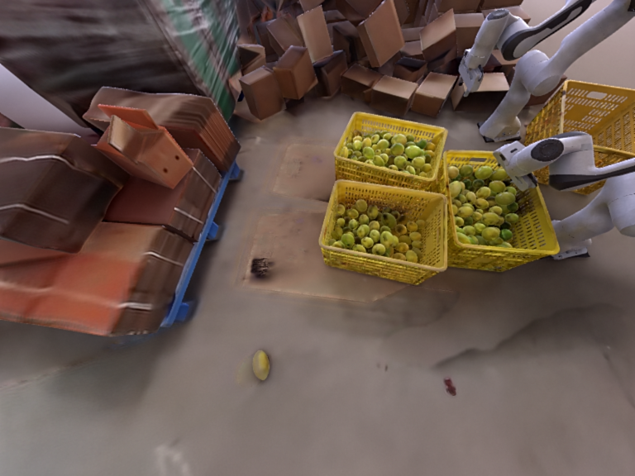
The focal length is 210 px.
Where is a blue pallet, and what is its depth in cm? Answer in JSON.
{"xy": [181, 309], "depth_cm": 100.0}
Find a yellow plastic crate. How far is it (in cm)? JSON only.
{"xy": [396, 273], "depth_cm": 94.1}
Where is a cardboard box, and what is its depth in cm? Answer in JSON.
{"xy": [396, 91], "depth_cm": 140.7}
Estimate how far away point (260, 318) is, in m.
1.000
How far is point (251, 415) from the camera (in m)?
0.848
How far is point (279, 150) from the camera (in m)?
1.451
